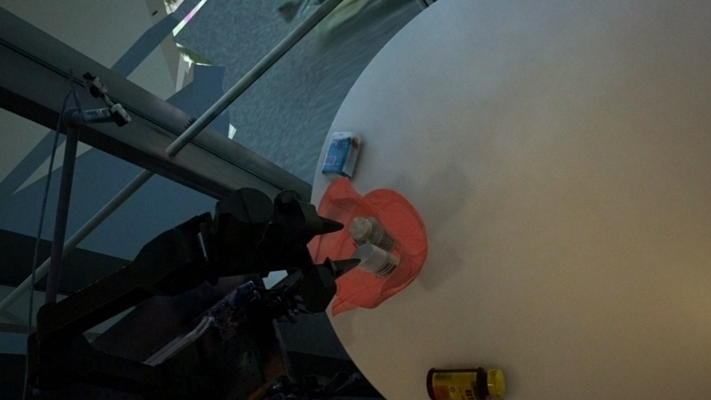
Query: Check: the spot at pixel (503, 73) nearer than 70 in to camera? True or false?
Result: True
Query: Estimate, in the real 3D scene, the distance from the spot at pixel (503, 73) to the brown bottle at pixel (476, 390). [inches]
Result: Approx. 21.8 in
Query: how much farther is the spot at pixel (469, 38) compared to the brown bottle at pixel (476, 390)
[inches]
Result: Approx. 10.7 in
Query: The spot at pixel (445, 329) and the spot at pixel (295, 284): which one is nearer to the camera?
Result: The spot at pixel (445, 329)
